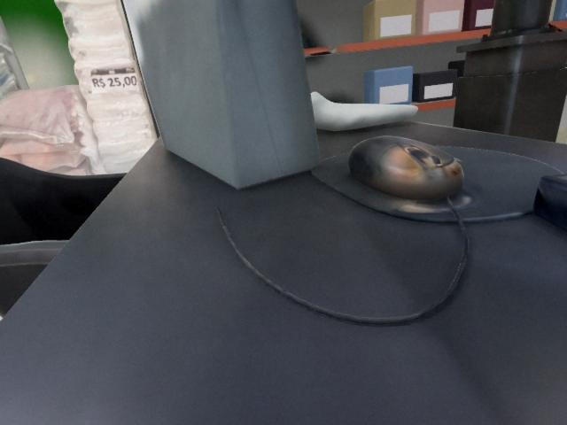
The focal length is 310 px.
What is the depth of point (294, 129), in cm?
30.6
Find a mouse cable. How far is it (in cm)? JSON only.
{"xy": [368, 320], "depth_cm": 11.8}
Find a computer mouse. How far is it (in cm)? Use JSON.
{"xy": [426, 164], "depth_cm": 21.0}
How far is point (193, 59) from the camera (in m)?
0.323
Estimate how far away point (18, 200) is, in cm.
90.5
